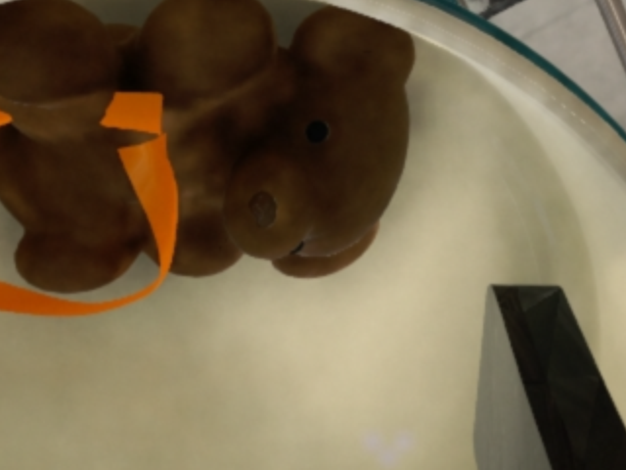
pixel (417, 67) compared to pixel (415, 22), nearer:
pixel (415, 22)
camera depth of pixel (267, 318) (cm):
17
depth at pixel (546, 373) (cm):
10
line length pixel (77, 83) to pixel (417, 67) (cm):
5
